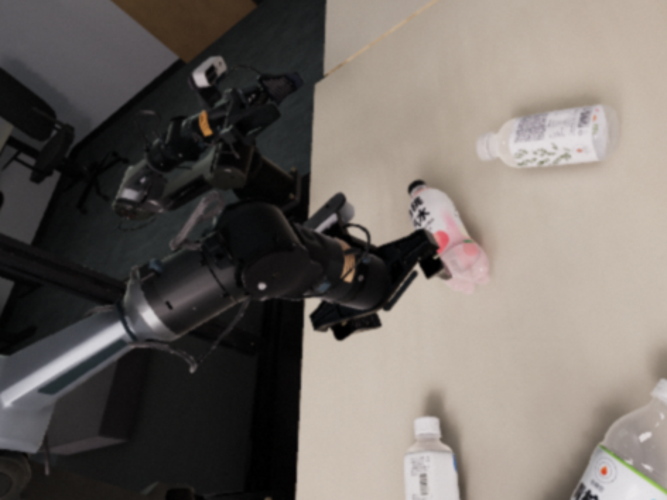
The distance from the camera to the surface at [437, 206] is 64.7cm.
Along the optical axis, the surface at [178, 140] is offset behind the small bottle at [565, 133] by 26.2cm.
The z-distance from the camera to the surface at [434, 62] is 89.4cm.
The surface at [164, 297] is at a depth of 34.5cm.
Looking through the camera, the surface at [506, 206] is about 64.5cm away.
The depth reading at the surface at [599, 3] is 69.5cm.
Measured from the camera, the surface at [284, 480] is 76.8cm away.
